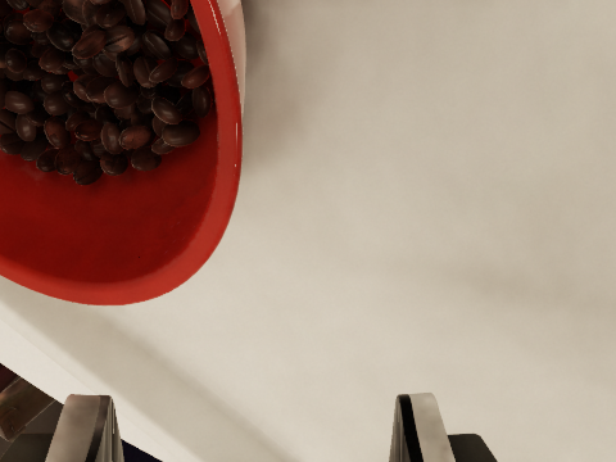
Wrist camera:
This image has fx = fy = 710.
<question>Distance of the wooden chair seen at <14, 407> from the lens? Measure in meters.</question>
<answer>0.741 meters</answer>
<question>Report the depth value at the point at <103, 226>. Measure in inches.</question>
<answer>9.3 inches</answer>
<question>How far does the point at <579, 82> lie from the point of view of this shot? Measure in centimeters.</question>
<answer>17.8 centimeters</answer>
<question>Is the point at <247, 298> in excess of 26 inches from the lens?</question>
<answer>no</answer>
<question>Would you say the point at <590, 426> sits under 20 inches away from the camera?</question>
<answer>yes</answer>
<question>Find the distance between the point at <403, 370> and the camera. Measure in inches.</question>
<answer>10.2 inches</answer>
